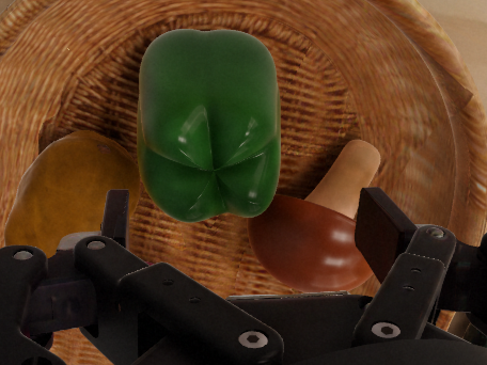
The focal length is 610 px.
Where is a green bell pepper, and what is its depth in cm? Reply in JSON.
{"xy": [233, 161], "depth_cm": 23.6}
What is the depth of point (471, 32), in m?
0.31
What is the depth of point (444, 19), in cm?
30.6
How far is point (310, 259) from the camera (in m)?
0.27
